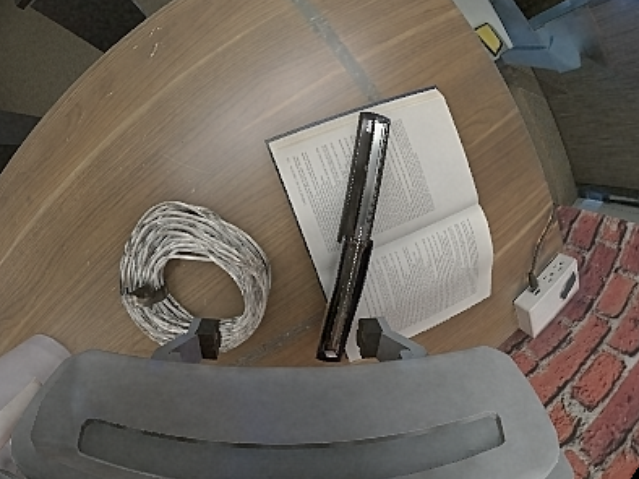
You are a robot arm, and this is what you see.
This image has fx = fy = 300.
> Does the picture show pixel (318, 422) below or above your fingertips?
Below.
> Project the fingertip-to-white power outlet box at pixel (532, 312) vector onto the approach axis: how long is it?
14.7 centimeters.
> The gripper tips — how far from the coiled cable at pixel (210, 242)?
17.6 centimeters.
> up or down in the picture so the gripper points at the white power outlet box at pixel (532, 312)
Down.
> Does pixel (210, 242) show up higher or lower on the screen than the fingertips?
Higher.
